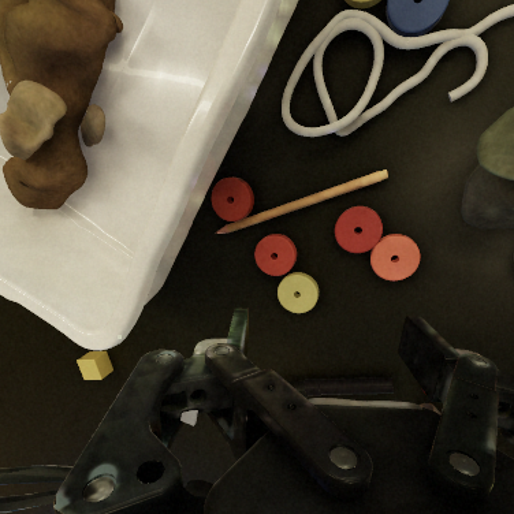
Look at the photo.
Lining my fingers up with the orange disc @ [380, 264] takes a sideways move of 2.5 in right.
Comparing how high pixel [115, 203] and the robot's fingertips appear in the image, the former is higher.
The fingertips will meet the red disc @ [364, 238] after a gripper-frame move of 1.9 in right, 0.8 in up and 4.4 in forward.
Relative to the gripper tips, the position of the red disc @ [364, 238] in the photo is higher.
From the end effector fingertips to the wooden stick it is 5.4 in.
